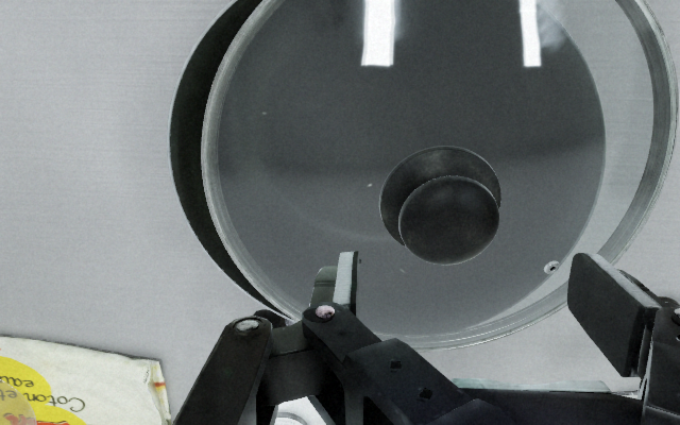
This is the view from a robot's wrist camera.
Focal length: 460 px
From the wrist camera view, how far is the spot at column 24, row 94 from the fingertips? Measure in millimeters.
378 millimeters
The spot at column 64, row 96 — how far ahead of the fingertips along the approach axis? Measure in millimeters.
212 millimeters
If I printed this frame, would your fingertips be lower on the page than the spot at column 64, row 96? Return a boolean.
true
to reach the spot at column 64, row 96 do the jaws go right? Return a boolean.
false
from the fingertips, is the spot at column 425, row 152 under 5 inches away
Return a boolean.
true
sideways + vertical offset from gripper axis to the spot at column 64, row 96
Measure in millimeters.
left 276 millimeters, up 35 millimeters
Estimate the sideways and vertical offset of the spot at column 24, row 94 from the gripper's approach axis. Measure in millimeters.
left 309 millimeters, up 37 millimeters
